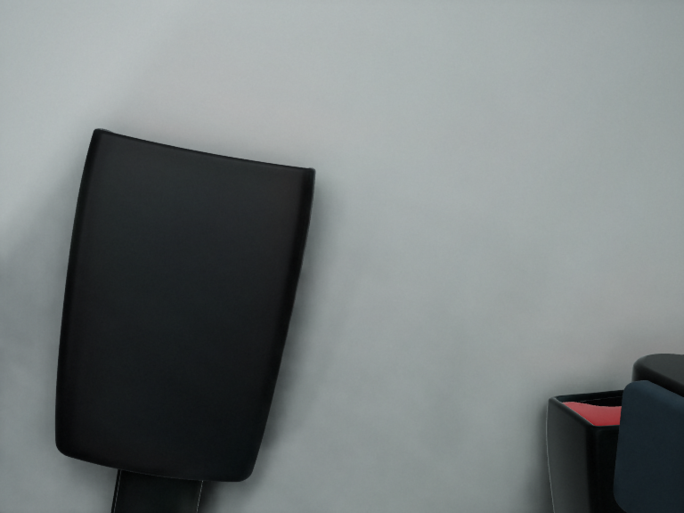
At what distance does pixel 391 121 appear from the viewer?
210 millimetres

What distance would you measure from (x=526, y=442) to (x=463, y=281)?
0.148 feet

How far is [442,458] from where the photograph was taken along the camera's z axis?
8.32 inches

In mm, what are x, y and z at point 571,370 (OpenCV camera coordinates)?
(60, 30, 214)

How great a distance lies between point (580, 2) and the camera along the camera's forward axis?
0.21 metres

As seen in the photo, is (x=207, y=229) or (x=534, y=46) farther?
(x=534, y=46)

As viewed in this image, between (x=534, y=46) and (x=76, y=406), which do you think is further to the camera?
(x=534, y=46)

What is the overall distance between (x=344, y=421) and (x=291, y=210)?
6.3 centimetres

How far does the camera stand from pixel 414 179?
0.691 feet

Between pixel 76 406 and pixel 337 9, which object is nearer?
pixel 76 406

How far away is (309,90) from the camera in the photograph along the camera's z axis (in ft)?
0.68

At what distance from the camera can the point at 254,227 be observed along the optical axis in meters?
0.17

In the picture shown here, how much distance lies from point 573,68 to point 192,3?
0.327ft

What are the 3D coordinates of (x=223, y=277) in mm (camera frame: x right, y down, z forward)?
(-25, 4, 175)

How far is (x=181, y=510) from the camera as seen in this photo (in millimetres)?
197

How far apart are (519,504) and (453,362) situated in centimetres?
4.1

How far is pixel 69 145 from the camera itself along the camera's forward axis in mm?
203
